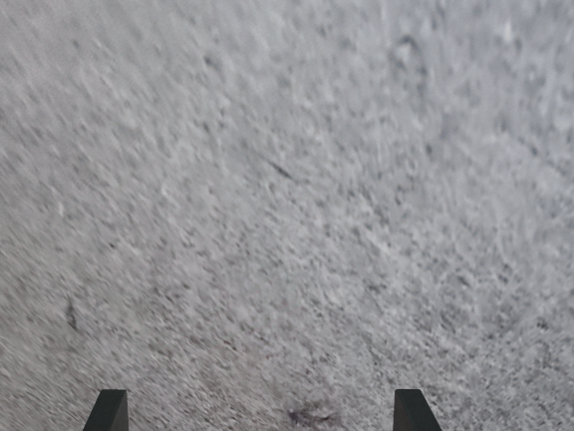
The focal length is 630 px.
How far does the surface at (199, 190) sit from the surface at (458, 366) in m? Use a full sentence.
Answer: The Euclidean distance from the surface at (458, 366) to the surface at (199, 190) measures 0.221 meters.
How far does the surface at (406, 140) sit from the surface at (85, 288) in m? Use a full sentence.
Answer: The Euclidean distance from the surface at (85, 288) to the surface at (406, 140) measures 0.281 meters.
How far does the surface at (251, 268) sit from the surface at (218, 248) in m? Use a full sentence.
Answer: The Euclidean distance from the surface at (218, 248) to the surface at (251, 268) measures 0.028 meters.
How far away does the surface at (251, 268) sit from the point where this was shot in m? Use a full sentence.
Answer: The distance between the camera and the surface at (251, 268) comes out to 0.458 meters.
